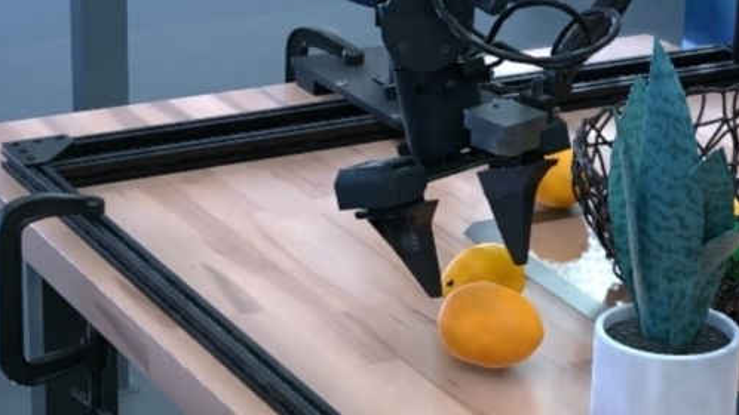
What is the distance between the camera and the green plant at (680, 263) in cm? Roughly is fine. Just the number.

139

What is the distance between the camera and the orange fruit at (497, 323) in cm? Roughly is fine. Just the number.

153

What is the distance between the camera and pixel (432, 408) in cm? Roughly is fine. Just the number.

150

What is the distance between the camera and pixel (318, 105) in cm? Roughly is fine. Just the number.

206

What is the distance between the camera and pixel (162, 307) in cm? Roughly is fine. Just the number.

164

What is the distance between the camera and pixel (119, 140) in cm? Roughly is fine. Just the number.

195

